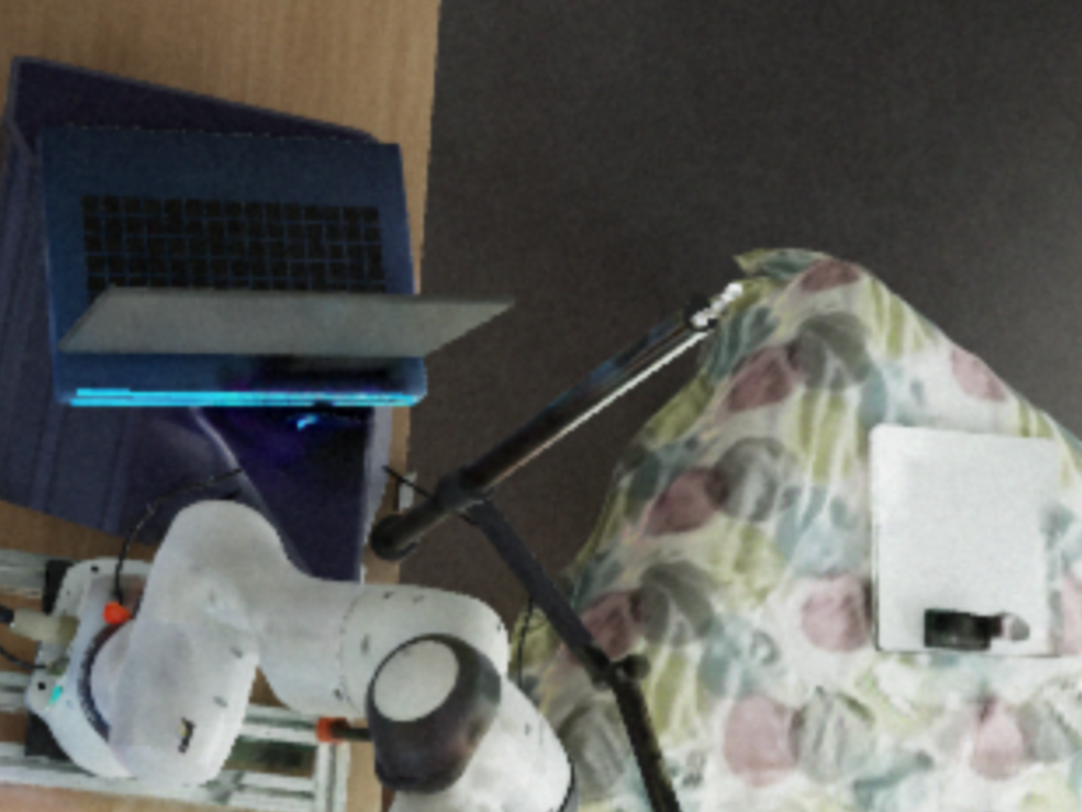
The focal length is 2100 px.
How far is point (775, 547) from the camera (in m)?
2.877
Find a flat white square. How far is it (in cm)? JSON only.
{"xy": [908, 554], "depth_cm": 292.1}
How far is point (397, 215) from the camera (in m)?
2.102
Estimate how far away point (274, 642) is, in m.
1.686
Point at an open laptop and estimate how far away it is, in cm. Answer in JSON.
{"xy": [208, 323], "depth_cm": 186.2}
